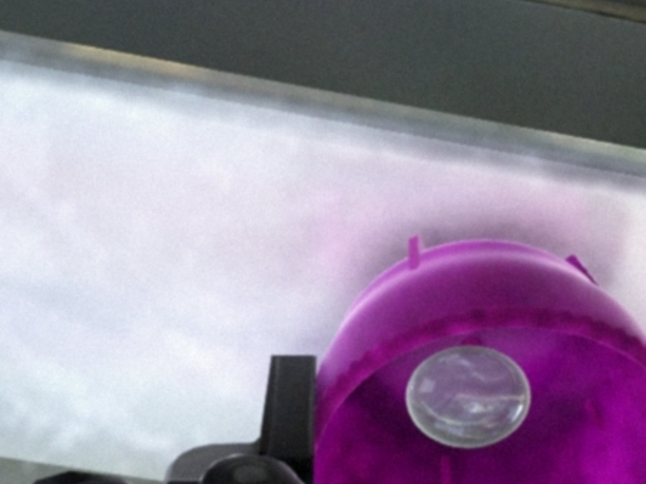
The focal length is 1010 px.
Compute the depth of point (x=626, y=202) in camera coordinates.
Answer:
6.8 in.
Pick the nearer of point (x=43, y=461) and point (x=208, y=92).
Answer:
Point (x=208, y=92).
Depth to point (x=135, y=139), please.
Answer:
6.6 in.
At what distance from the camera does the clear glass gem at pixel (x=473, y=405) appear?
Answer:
6.8 in.
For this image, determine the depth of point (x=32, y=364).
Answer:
7.6 in.
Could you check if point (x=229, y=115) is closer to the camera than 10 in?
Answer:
Yes.
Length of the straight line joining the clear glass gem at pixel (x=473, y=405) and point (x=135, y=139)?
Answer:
2.9 in.
